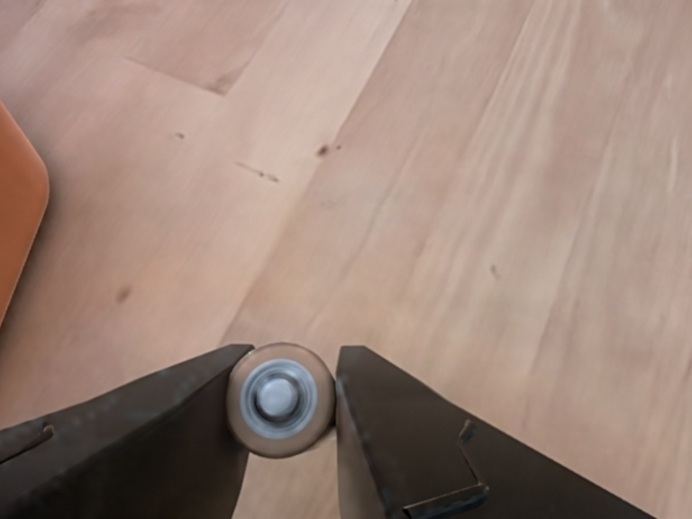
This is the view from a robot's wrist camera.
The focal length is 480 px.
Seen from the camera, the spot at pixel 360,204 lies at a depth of 17.1 cm.
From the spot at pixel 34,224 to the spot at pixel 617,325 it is 19.6 cm.
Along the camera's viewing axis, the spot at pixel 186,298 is 16.1 cm out.
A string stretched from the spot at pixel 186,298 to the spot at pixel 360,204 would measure 6.8 cm.
